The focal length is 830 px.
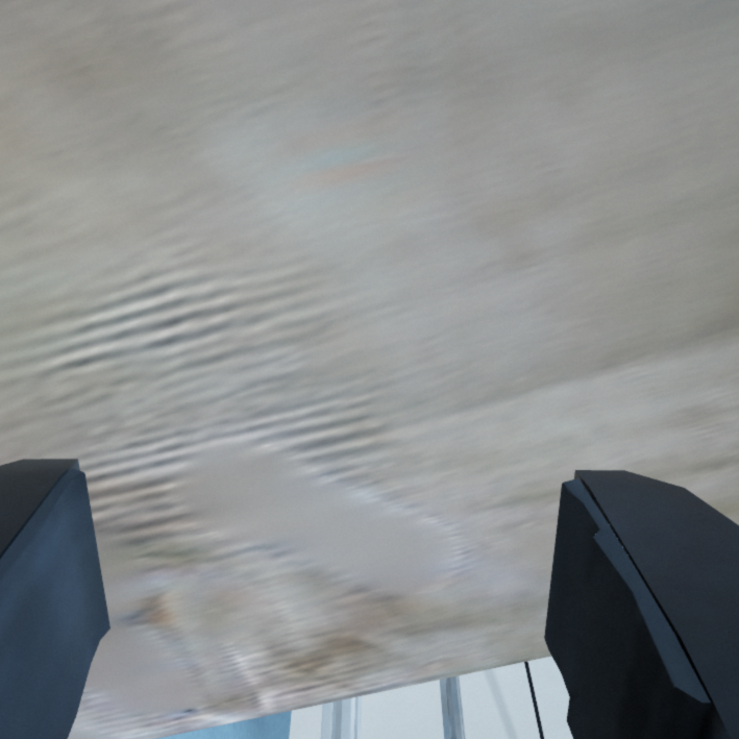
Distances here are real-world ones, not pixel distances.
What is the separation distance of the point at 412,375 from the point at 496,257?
3.9 centimetres

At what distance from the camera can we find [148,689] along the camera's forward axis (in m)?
0.29

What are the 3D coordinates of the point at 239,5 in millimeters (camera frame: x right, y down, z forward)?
(-27, -76, 175)

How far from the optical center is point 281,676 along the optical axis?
0.28m

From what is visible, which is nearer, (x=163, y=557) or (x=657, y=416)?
(x=657, y=416)

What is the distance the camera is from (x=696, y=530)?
0.252ft

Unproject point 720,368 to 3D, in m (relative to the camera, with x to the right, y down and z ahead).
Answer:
(0.093, 0.000, 0.220)

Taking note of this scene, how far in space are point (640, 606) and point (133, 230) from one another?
165 mm

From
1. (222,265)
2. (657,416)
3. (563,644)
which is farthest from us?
(657,416)

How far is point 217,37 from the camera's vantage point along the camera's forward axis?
0.18 meters

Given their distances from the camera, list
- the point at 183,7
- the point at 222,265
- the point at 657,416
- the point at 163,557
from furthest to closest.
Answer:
the point at 163,557 → the point at 657,416 → the point at 222,265 → the point at 183,7

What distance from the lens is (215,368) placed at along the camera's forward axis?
221 millimetres

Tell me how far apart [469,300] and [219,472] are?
8.8 cm

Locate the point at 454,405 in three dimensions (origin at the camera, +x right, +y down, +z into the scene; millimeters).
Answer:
(23, 10, 227)

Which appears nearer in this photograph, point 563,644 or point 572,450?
point 563,644

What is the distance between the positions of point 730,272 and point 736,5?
0.06 metres

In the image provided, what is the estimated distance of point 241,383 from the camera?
0.22 metres

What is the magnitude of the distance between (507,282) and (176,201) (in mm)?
83

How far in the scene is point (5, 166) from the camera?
0.19 m

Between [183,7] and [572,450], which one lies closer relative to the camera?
[183,7]

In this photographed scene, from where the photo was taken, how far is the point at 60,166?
0.633 ft

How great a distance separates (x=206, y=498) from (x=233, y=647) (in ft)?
0.21

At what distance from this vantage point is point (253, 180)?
195 mm
